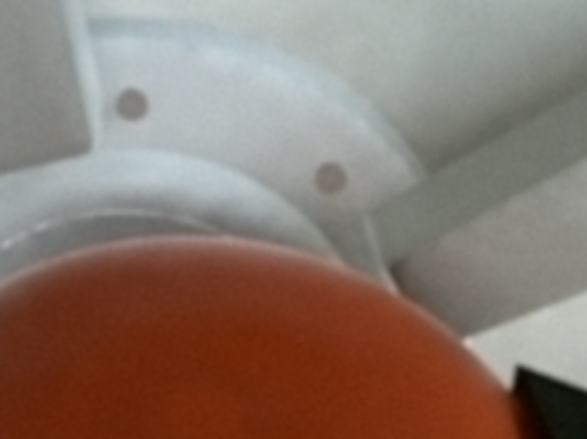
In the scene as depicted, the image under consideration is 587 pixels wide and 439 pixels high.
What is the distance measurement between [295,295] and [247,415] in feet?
0.036

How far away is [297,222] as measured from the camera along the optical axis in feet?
0.367

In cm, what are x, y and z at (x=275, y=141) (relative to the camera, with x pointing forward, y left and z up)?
(11.0, 0.1, 0.6)

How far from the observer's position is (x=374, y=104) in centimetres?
11.4

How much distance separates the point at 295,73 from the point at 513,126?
20 millimetres

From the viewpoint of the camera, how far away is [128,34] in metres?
0.106

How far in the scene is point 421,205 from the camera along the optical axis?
10.8 cm

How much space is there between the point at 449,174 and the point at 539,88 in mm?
12

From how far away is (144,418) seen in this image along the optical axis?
0.076m

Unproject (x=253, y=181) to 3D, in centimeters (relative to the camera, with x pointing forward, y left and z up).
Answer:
(11.1, 0.3, 0.3)

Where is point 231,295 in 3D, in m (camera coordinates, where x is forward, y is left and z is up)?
(0.084, 0.004, -0.005)

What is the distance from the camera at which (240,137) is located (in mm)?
109

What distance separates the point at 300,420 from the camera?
0.252ft

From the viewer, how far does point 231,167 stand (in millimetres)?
110

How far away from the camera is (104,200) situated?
107 millimetres
